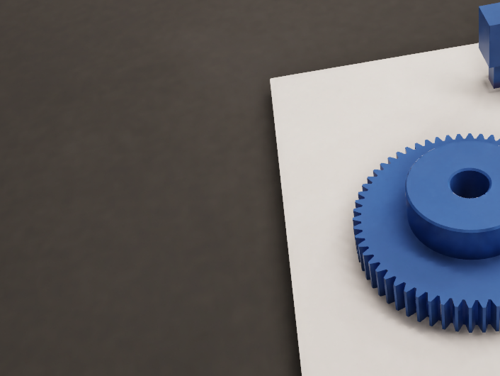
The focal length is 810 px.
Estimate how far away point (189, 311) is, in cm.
22.0
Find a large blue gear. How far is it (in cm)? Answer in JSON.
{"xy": [474, 196], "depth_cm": 21.7}
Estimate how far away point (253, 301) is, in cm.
22.0
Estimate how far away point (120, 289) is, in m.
0.229
